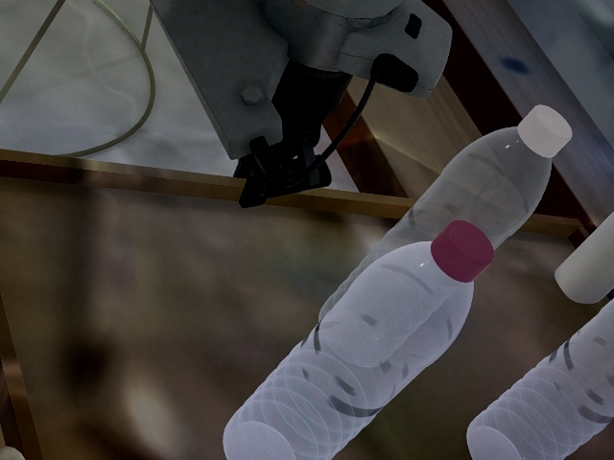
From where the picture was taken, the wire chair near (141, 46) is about 205.0 centimetres away.
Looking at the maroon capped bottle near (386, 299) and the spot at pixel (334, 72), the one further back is the spot at pixel (334, 72).
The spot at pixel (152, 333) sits 71.2 centimetres from the camera.
